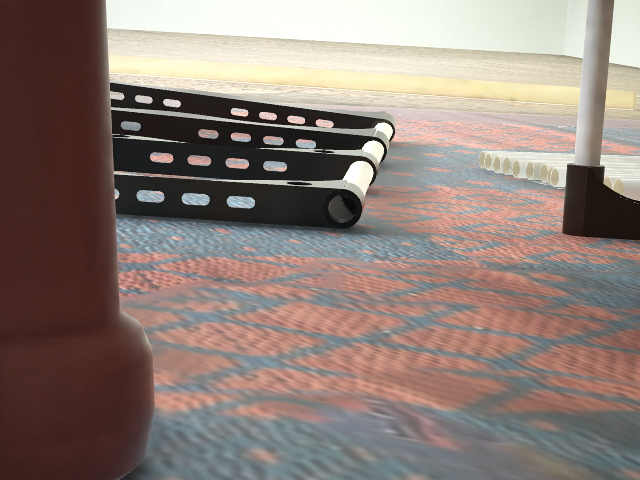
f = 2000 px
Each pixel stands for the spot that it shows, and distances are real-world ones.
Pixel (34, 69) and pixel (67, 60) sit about 11 millimeters from each other.
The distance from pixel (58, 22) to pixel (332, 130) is 908 millimeters.
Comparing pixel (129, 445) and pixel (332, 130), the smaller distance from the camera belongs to pixel (129, 445).
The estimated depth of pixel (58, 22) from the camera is 449 millimeters.
